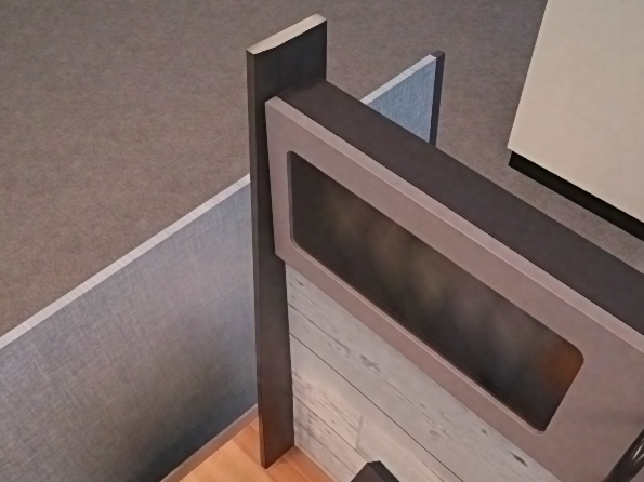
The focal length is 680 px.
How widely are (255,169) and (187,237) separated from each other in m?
0.290

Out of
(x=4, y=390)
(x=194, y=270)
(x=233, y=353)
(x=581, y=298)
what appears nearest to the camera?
(x=581, y=298)

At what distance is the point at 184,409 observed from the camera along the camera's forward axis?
0.879m

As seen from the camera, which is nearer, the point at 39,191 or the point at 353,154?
the point at 353,154

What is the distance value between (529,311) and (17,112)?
6.607ft

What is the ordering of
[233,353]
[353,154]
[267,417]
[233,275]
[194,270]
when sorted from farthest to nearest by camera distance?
[233,353], [233,275], [194,270], [267,417], [353,154]

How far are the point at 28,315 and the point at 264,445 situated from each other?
1.023 m

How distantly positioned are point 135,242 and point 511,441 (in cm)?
141.6

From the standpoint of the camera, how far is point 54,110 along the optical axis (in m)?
2.058

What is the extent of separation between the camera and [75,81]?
215.6 cm

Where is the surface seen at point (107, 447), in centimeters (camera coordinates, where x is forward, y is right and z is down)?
(79.7, -25.2, 24.4)

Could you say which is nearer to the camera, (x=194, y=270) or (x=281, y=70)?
(x=281, y=70)

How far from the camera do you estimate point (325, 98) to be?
426 millimetres

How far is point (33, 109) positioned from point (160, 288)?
60.96 inches

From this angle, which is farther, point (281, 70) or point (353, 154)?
point (281, 70)

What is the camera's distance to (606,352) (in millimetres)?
319

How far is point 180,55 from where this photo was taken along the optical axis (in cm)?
225.8

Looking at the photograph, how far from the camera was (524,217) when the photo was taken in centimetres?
35.9

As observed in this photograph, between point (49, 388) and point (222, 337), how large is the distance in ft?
0.776

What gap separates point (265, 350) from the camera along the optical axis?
2.011ft

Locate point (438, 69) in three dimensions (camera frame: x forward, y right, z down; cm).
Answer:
(95.0, 16.1, -23.4)

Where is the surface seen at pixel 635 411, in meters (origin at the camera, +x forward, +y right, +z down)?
(0.325, 0.153, 0.083)

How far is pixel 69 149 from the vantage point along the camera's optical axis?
194.2 cm
